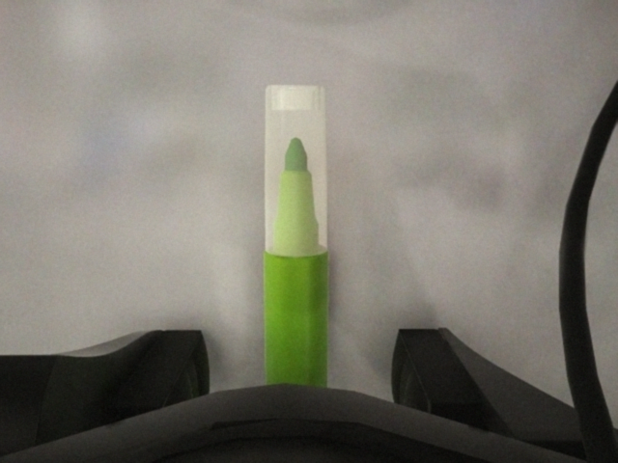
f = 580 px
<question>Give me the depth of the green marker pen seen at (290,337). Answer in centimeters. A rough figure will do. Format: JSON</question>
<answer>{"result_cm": 13}</answer>
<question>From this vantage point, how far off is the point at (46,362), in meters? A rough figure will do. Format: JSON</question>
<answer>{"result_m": 0.08}</answer>
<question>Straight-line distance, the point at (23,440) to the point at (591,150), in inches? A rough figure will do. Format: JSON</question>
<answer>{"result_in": 3}</answer>
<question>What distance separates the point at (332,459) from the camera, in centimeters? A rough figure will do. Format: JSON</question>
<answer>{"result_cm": 5}</answer>
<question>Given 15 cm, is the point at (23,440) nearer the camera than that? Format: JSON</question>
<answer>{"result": true}</answer>
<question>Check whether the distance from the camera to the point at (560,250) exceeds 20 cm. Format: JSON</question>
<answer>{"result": false}</answer>
